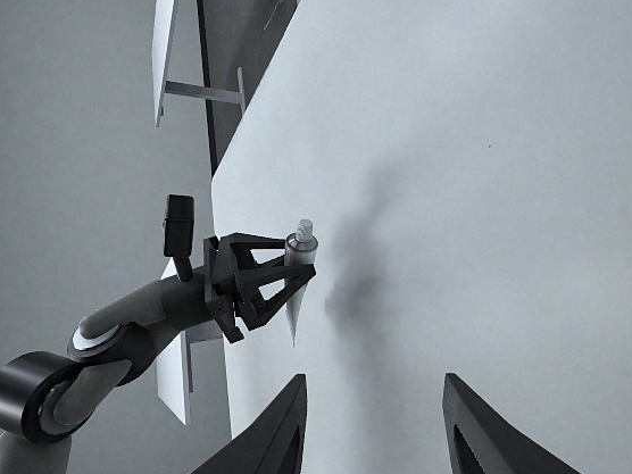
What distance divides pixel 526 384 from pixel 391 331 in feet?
0.491

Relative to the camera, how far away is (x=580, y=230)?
0.205 meters

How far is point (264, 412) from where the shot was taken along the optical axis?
97 mm

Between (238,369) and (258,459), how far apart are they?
907mm

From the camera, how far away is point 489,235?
0.264 metres

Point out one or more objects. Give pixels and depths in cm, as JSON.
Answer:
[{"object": "silver toothpaste tube", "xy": [297, 255], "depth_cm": 39.2}]

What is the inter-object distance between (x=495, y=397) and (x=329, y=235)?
0.911 feet

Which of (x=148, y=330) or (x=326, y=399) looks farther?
(x=326, y=399)

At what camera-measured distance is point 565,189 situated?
0.212 metres

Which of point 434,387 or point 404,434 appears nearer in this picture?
point 434,387

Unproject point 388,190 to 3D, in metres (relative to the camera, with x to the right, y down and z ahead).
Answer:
(0.072, -0.046, 0.373)

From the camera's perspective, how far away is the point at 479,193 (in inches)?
10.65

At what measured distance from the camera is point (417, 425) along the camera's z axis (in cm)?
34.5

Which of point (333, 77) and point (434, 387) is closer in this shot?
point (434, 387)

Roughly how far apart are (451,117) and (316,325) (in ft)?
1.117

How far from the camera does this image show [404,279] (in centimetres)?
35.5

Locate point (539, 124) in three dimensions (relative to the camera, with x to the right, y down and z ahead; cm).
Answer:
(14.1, -7.1, 22.5)

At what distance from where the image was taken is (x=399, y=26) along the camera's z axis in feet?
1.140
